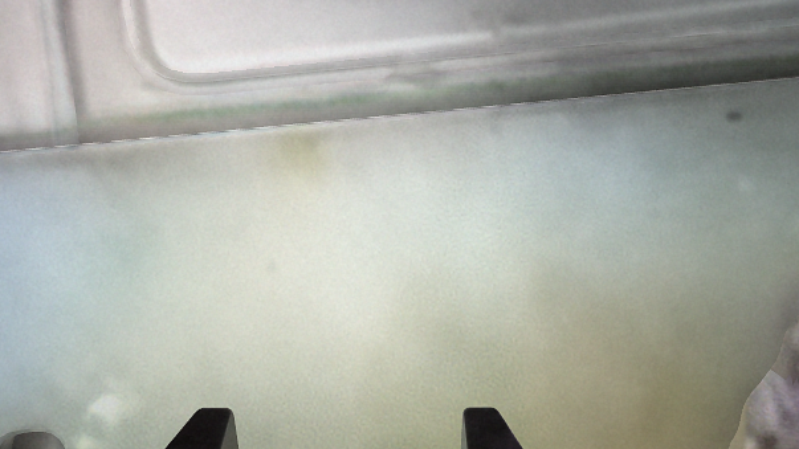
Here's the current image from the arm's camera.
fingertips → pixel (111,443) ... 13.0 cm
